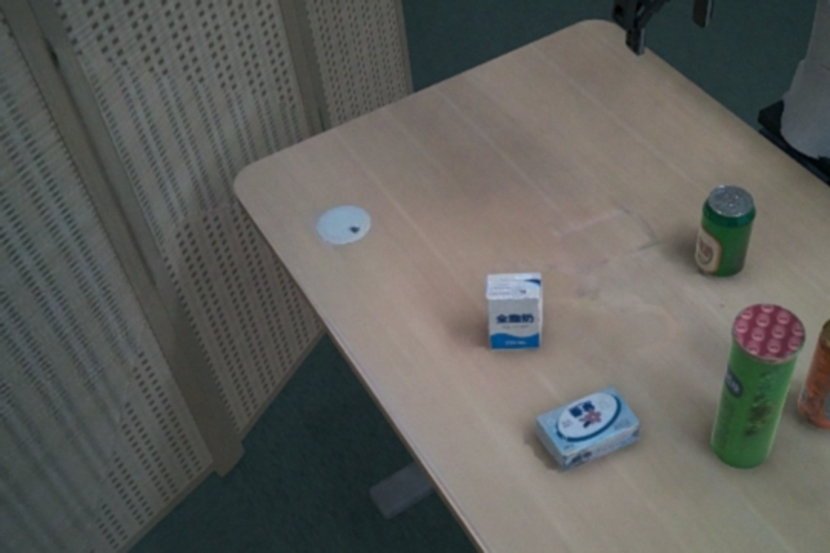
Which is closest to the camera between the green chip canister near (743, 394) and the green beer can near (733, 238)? green chip canister
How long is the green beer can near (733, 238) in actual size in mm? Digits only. 122
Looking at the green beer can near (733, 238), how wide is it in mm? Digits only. 65
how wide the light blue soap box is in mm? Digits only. 69
